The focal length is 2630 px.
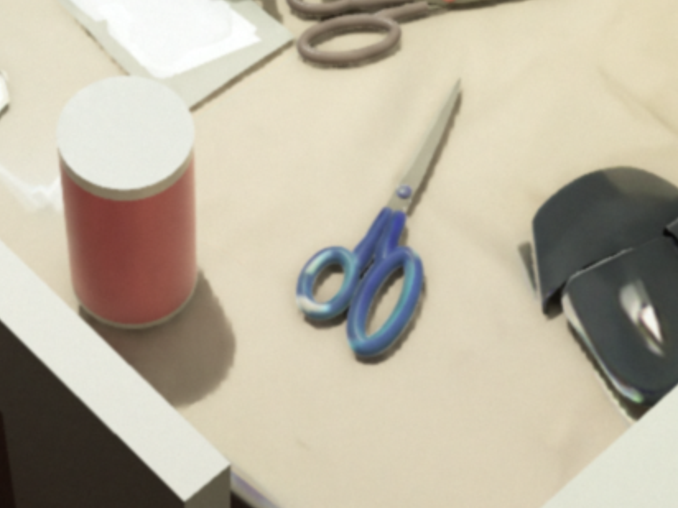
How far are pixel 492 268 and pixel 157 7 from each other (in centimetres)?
29.6

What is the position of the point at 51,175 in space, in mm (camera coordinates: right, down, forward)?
(-186, -51, 1696)

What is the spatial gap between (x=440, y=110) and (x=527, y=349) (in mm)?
181

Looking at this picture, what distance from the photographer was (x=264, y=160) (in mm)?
1708

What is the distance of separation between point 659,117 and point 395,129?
0.174m

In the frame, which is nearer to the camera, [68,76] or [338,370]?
[338,370]

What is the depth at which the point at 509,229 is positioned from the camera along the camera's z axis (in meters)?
1.687

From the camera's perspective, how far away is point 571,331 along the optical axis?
5.409 ft

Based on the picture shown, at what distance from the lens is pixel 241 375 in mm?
1624

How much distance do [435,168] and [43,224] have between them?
0.840 ft

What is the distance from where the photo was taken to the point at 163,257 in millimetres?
1577

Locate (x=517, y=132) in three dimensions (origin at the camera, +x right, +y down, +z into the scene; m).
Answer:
(0.117, -0.080, 1.727)

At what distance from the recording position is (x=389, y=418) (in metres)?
1.612

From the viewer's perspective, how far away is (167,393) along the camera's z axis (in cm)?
161.5

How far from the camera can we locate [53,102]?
1.726 metres

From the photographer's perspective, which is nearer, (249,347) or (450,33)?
(249,347)
